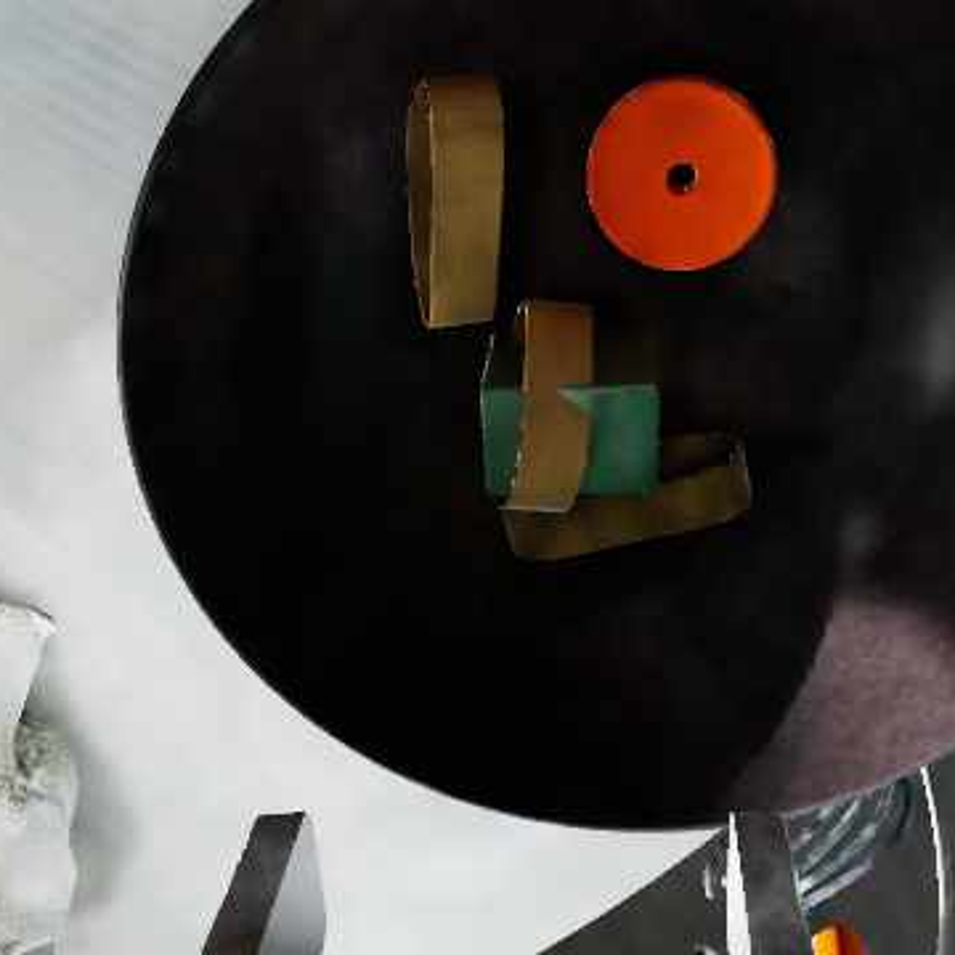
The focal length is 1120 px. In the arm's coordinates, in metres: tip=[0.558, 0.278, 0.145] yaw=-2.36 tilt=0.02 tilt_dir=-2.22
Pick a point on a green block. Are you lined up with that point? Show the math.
Green block: pixel (619, 383)
Spot straight below the gripper: (551, 503)
Gap right in the image ~ 0.013 m
Gap up in the image ~ 0.024 m
Image right, in the arm's axes = (cos(yaw), sin(yaw)) = (cos(-2.36), sin(-2.36)) = (-0.710, -0.704)
Image up, in the arm's axes = (-sin(yaw), cos(yaw)) = (0.704, -0.710)
Move = gap right * image right + gap up * image up = 0.013 * (-0.710, -0.704) + 0.024 * (0.704, -0.710) = (0.008, -0.026) m
Goal = tip + move = (0.558, 0.278) + (0.008, -0.026) = (0.566, 0.252) m
Length of the move = sqrt(0.008**2 + (-0.026)**2) = 0.027 m
Lined up (within 0.02 m)? 0.027 >= 0.02, so no
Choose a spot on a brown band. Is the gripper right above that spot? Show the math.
Brown band: pixel (537, 481)
Spot straight below the gripper: (551, 503)
Gap right in the image ~ -0.003 m
Gap up in the image ~ 0.007 m
Image right, in the arm's axes = (cos(yaw), sin(yaw)) = (cos(-2.36), sin(-2.36)) = (-0.710, -0.704)
Image up, in the arm's axes = (-sin(yaw), cos(yaw)) = (0.704, -0.710)
Move = gap right * image right + gap up * image up = -0.003 * (-0.710, -0.704) + 0.007 * (0.704, -0.710) = (0.007, -0.003) m
Goal = tip + move = (0.558, 0.278) + (0.007, -0.003) = (0.565, 0.275) m
Length of the move = sqrt(0.007**2 + (-0.003)**2) = 0.008 m
Lined up (within 0.02 m)? 0.008 < 0.02, so yes
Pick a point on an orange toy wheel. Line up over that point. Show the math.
Orange toy wheel: pixel (704, 234)
Spot straight below the gripper: (551, 503)
Gap right in the image ~ 0.030 m
Gap up in the image ~ 0.046 m
Image right, in the arm's axes = (cos(yaw), sin(yaw)) = (cos(-2.36), sin(-2.36)) = (-0.710, -0.704)
Image up, in the arm's axes = (-sin(yaw), cos(yaw)) = (0.704, -0.710)
Move = gap right * image right + gap up * image up = 0.030 * (-0.710, -0.704) + 0.046 * (0.704, -0.710) = (0.011, -0.054) m
Goal = tip + move = (0.558, 0.278) + (0.011, -0.054) = (0.569, 0.224) m
Length of the move = sqrt(0.011**2 + (-0.054)**2) = 0.055 m
Already lined up (within 0.02 m)? 0.055 >= 0.02, so no
